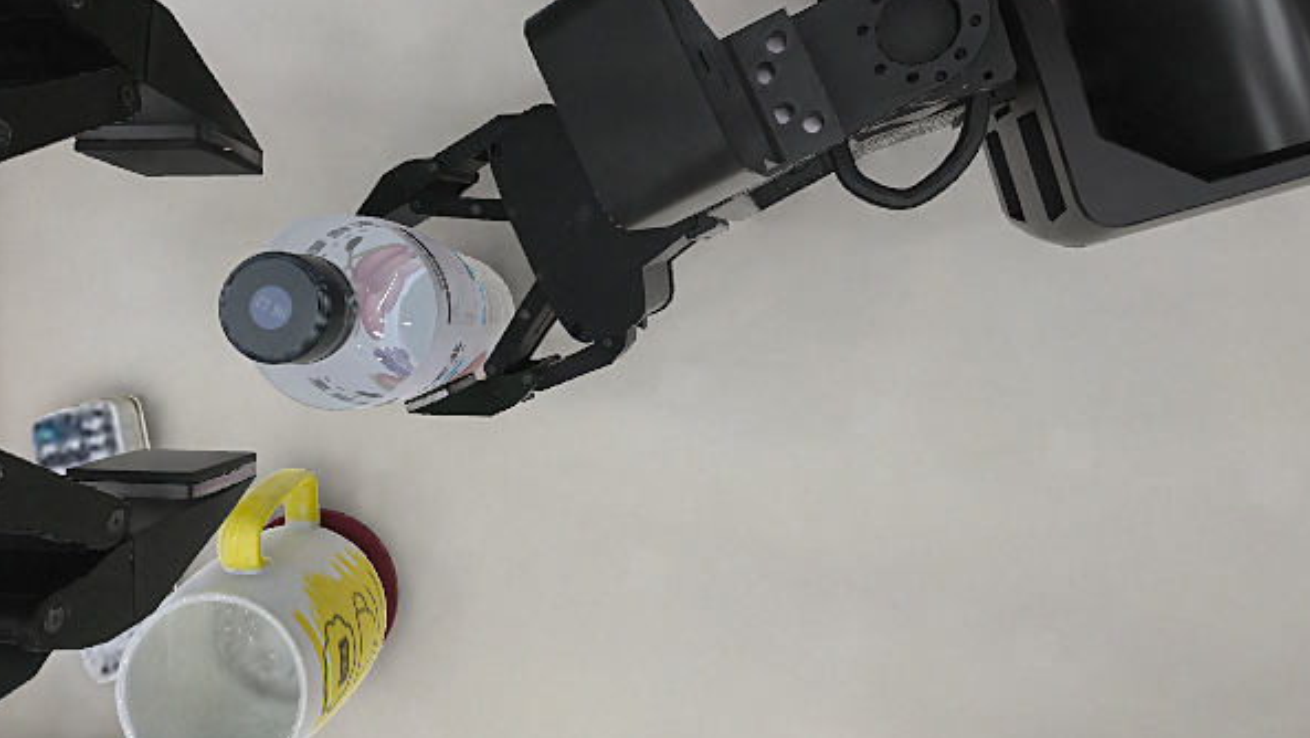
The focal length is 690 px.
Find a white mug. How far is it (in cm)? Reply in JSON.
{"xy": [184, 697], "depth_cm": 32.1}
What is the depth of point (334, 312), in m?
0.184
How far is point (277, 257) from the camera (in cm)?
18.1
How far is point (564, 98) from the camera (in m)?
0.132
